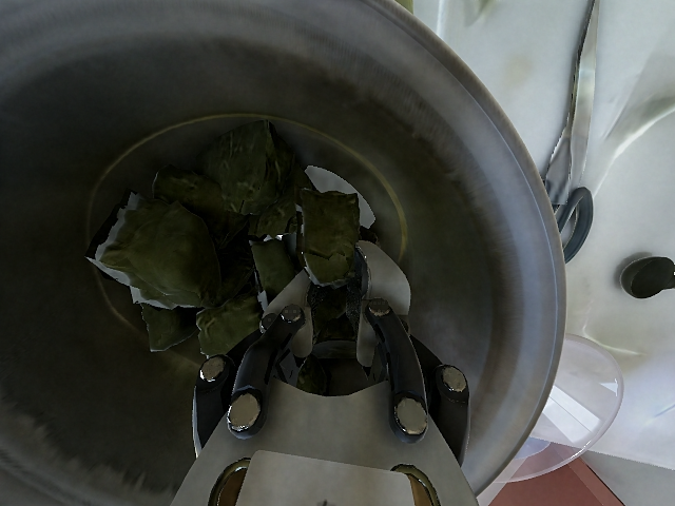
1. depth of pixel (645, 408)
27.1 cm
2. Say which is more distant from the camera: the dark green chunks at (340, 228) or the scissors at (579, 116).
the scissors
3. which one is more distant pixel (666, 235) or pixel (234, 186)
pixel (666, 235)
4. what is distance of pixel (289, 1) to the camera
4.9 cm
5. What's the camera's distance to the black measuring spoon at (654, 277)?
20.8 cm
6. Pixel (642, 427) farther than pixel (49, 129) by?
20.4 cm
7. Checking: how far is the black measuring spoon at (654, 277) from pixel (289, 1)?
36.1 cm
8. Measure how far the scissors at (579, 116) and the dark green chunks at (340, 228) are from each other.
20.9 cm
